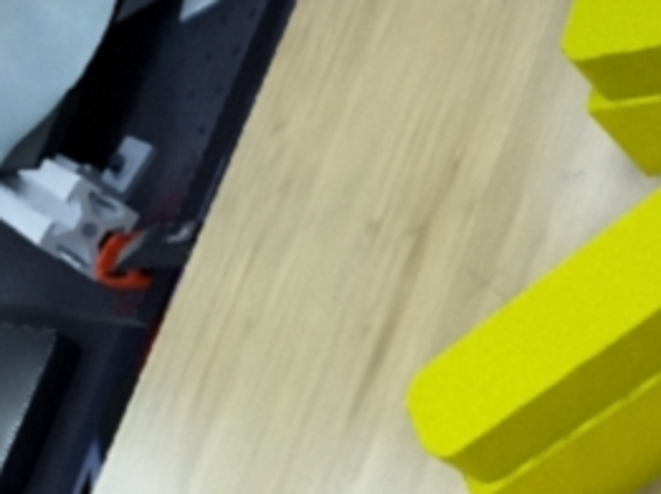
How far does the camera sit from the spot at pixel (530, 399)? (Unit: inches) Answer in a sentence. The spot at pixel (530, 399) sits 10.1 inches from the camera.
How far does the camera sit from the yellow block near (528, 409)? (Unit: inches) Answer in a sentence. The yellow block near (528, 409) sits 10.1 inches from the camera.
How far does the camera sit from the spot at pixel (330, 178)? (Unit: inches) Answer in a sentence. The spot at pixel (330, 178) sits 17.5 inches from the camera.
